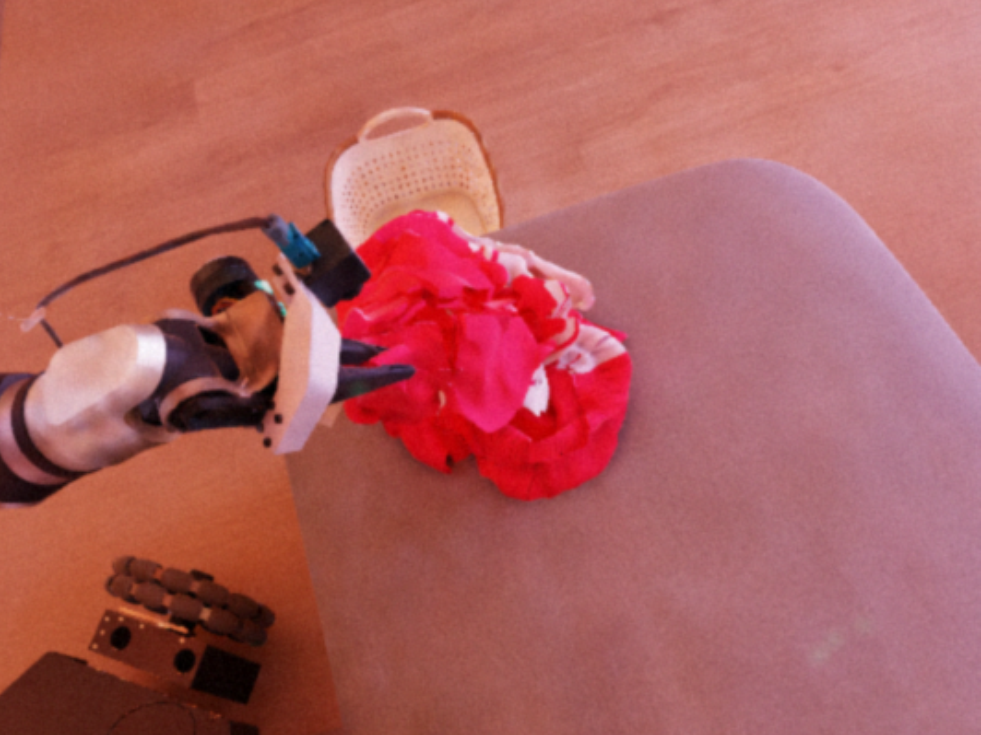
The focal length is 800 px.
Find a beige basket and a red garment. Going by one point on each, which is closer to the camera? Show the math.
Beige basket: at (489, 210), depth ≈ 117.2 cm
Red garment: at (460, 280), depth ≈ 55.0 cm
Depths: 55.0 < 117.2
Closer: red garment
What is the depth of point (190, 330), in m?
0.42
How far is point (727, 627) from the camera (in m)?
0.54
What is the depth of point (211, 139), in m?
1.47
